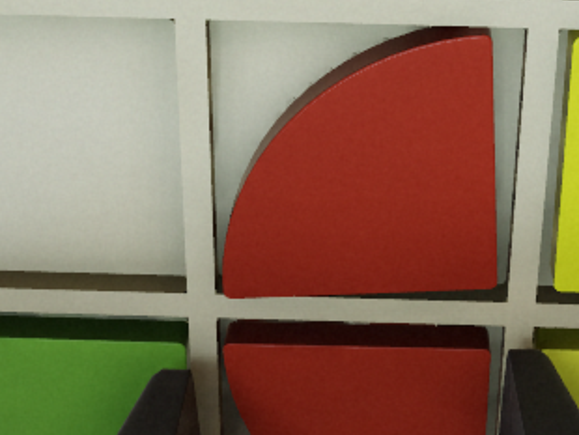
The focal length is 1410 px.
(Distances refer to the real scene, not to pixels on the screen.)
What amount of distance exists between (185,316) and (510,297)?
0.098 ft

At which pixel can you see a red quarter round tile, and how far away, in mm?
(361,165), 121 mm

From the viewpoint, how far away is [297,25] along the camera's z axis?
0.119m

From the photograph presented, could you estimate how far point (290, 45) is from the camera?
0.120m

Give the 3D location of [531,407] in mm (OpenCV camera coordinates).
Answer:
(19, 15, 113)

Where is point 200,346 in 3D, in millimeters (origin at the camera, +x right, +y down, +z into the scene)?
(-8, 12, 133)

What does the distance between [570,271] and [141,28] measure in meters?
0.043

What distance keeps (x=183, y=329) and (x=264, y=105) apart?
24 millimetres

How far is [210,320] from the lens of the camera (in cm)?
13.2

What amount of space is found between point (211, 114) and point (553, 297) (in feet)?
0.117

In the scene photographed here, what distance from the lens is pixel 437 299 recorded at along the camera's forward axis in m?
0.129

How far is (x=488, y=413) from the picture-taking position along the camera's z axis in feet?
0.453

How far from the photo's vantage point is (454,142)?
11.9cm

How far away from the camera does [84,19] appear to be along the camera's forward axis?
0.394ft

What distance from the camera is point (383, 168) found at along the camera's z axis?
0.396 feet
